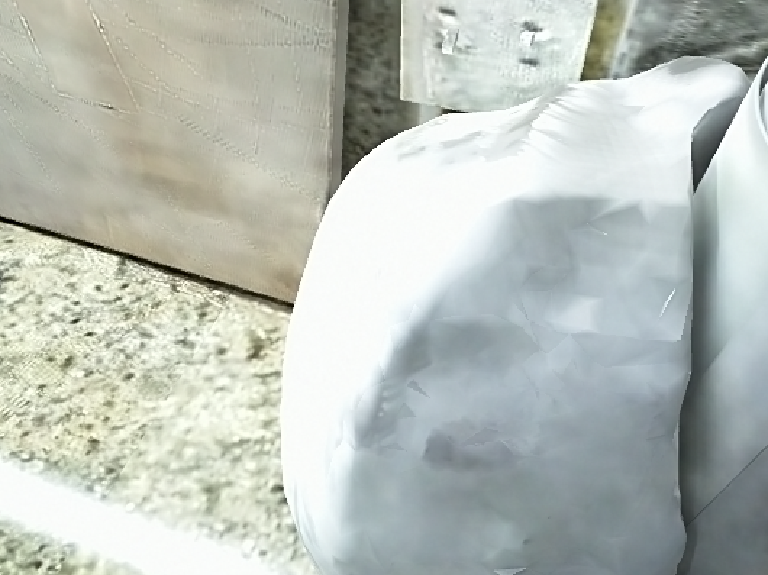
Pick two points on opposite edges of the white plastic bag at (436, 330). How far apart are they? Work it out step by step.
Real size ≈ 18.3 cm
Endpoints: (293, 310), (691, 367)
Size in pixels = √((691 - 293)² + (367 - 310)²) = 402 px
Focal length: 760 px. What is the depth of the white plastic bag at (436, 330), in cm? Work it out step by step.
Depth = focal length × real size / size in pixels = 760 × 18.3 / 402 = 34.6 cm
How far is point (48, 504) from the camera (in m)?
0.491
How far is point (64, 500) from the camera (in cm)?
49.3
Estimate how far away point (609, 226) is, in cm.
29.2
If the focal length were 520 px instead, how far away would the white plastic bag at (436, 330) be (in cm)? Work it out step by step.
Depth = focal length × real size / size in pixels = 520 × 18.3 / 402 = 23.7 cm
